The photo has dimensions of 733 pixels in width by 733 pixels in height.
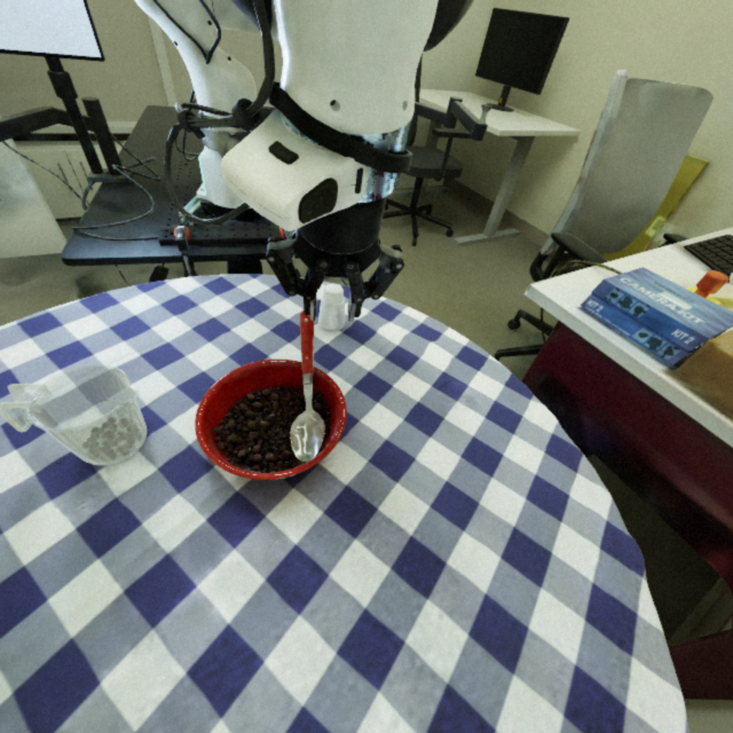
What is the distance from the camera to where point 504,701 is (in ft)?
0.935

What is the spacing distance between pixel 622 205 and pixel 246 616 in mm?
1773

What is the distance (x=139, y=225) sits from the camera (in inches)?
28.60

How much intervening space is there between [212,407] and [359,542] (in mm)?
219

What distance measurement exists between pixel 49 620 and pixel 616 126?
176.2 cm

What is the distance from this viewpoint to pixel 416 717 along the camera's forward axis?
27.2 cm

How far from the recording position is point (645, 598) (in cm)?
35.2

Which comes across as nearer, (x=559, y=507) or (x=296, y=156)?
(x=296, y=156)

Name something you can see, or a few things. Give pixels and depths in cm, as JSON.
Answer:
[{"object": "spoon", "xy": [304, 430], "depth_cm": 41.8}, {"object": "red bowl", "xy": [212, 403], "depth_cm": 39.2}, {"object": "desk chair", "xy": [654, 154], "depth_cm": 127.4}, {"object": "clear jug", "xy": [97, 393], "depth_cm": 38.5}, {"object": "blue carton", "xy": [641, 286], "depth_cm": 68.1}]

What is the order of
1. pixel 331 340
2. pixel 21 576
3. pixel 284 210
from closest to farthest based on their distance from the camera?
pixel 284 210 < pixel 21 576 < pixel 331 340

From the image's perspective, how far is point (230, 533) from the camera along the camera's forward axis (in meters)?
0.347

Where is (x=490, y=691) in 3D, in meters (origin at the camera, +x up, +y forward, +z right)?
(-0.272, 0.288, 0.104)

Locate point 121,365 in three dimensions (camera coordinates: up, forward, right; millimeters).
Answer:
(1, 473, -336)

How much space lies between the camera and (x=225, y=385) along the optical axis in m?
0.409

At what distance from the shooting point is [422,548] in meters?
0.359

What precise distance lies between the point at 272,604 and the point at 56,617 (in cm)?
17.4

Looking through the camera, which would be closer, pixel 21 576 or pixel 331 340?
pixel 21 576

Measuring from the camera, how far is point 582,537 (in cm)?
38.8
